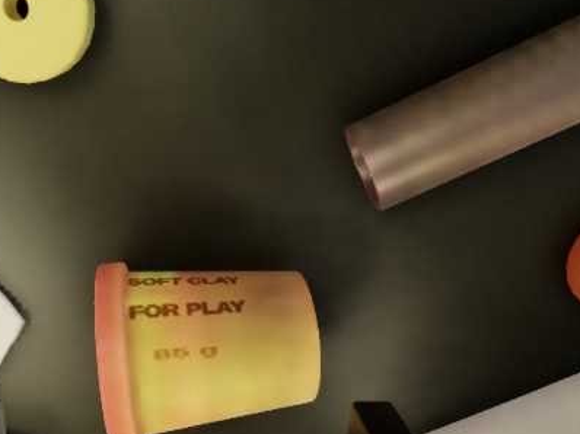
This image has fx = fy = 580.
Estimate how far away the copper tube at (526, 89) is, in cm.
14.4
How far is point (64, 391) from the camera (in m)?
0.202
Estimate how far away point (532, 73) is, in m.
0.135
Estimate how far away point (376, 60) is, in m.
0.155
